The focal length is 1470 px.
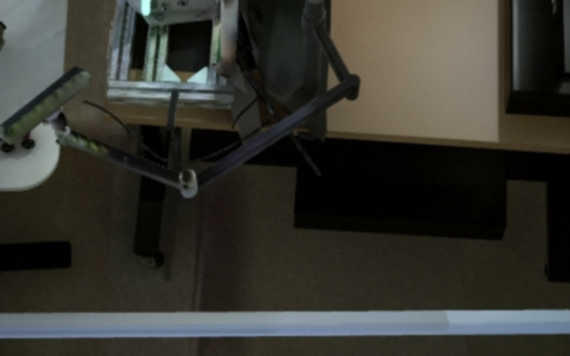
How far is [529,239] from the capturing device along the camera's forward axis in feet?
12.06

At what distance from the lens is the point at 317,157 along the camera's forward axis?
138.01 inches

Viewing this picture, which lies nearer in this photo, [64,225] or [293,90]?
[293,90]

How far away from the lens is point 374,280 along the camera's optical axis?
11.897 ft

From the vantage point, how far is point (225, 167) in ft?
8.04

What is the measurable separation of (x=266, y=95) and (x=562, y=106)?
59.3 centimetres

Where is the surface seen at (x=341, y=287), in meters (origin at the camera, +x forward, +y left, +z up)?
(3.618, -0.139, -0.270)

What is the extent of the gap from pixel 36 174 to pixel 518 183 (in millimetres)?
1367

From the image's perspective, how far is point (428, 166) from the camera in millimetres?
3496

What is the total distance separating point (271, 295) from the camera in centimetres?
360.7

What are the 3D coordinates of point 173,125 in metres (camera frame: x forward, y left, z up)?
(2.861, 0.218, 0.103)

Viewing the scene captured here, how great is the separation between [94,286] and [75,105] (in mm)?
508

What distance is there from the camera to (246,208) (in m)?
3.70

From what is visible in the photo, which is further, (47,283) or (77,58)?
(77,58)

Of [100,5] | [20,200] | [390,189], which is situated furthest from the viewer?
[100,5]

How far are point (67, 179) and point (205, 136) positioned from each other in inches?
15.15

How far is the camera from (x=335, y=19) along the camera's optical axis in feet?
10.04

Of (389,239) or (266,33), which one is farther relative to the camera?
(389,239)

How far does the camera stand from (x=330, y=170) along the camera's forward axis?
3490 mm

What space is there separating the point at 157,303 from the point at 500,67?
1.09 metres

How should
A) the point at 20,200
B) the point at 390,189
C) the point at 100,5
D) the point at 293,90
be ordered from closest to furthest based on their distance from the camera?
the point at 293,90
the point at 390,189
the point at 20,200
the point at 100,5

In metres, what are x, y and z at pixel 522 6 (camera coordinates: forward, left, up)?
(2.970, -0.481, 0.348)

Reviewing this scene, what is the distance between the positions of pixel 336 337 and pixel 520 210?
57.9 centimetres
